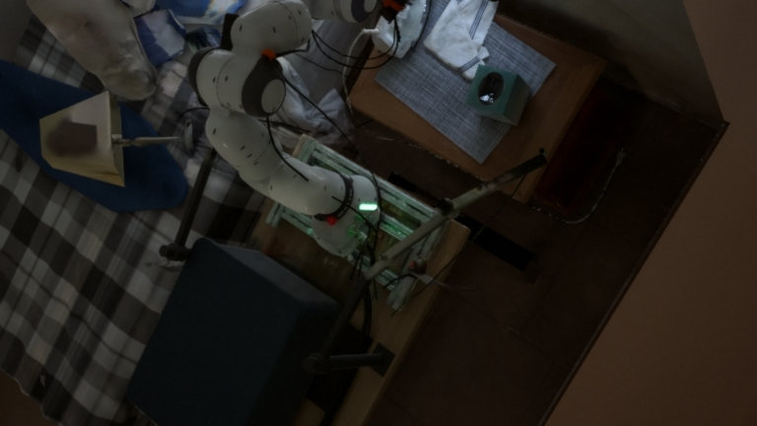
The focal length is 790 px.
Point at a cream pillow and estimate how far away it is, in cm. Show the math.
Position in the image: (128, 76)
Edges: (75, 59), (129, 10)
Apparent size = √((129 − 75)² + (59 − 10)²) = 73 px
Actual size ≈ 24.1 cm
Distance = focal length × actual size / apparent size = 790 × 24.1 / 73 = 260.8 cm
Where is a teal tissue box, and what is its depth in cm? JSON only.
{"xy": [501, 93], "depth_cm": 201.8}
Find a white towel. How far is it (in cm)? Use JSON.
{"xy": [467, 16], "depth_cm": 222.6}
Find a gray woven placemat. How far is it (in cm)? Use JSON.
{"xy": [423, 74], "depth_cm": 227.4}
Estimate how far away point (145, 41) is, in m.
2.674
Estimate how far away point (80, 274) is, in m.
2.737
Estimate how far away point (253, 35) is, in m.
1.551
